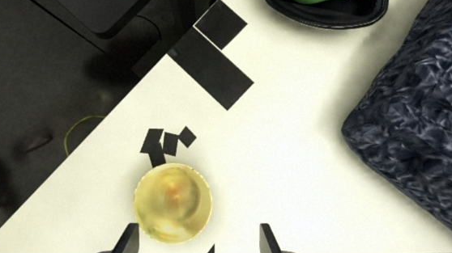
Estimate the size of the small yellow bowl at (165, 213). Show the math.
Actual span ≈ 8.1 cm
Edges: (172, 163), (172, 243)
Apparent span = 243 - 163 = 80 px
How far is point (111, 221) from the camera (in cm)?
27.4
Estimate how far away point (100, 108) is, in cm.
106.4
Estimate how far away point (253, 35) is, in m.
0.301
